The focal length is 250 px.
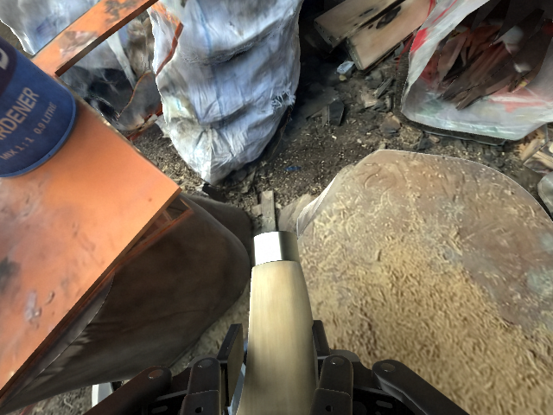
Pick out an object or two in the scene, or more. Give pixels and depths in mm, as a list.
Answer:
- log [150, 293]: 212 mm

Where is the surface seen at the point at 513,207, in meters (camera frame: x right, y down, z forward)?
(0.249, 0.000, 0.263)

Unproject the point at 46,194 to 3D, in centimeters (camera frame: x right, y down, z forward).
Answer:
(-18.1, -1.1, 19.7)

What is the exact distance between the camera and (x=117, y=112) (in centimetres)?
57.9

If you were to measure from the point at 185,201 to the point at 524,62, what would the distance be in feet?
2.350

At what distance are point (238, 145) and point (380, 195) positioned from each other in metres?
0.296

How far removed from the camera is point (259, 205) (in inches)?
19.82

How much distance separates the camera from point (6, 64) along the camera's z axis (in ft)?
0.566

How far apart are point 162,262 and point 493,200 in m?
0.343

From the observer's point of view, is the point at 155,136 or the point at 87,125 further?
the point at 155,136

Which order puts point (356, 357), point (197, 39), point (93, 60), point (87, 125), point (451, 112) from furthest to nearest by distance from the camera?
point (451, 112), point (93, 60), point (197, 39), point (87, 125), point (356, 357)

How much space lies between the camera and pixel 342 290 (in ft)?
0.774

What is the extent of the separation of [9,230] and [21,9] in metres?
0.431

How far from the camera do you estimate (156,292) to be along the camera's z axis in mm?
219

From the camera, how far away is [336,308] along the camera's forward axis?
0.229 m

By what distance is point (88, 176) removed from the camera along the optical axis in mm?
196

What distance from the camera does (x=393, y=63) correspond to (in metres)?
0.626

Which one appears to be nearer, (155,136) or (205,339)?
(205,339)
